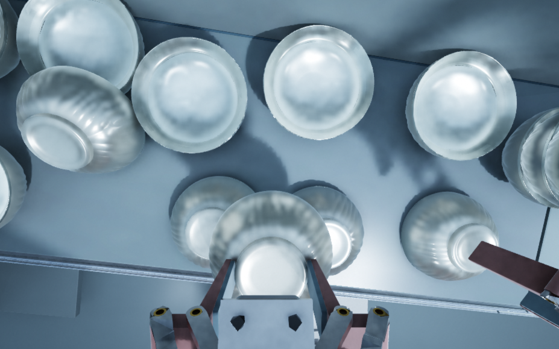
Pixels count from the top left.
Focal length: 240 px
Say whether the spot at pixel (404, 32) is located less than 0.4 metres from the camera that shot this.
Options: Yes | No
=> Yes
In this picture, how far from the camera is the spot at pixel (61, 147)?
Options: 0.223 metres | 0.151 metres
=> 0.223 metres
Need the closer of the spot at pixel (2, 307) and the steel bowl seen at (168, 97) to the camera.
Options: the spot at pixel (2, 307) | the steel bowl seen at (168, 97)
=> the steel bowl seen at (168, 97)
For the spot at pixel (106, 286) and the spot at pixel (382, 25), which is farther from the camera?
Options: the spot at pixel (106, 286) | the spot at pixel (382, 25)
=> the spot at pixel (106, 286)
Say which is nearer to the lens: the spot at pixel (388, 219) or the spot at pixel (347, 2).
Options: the spot at pixel (388, 219) | the spot at pixel (347, 2)
=> the spot at pixel (347, 2)
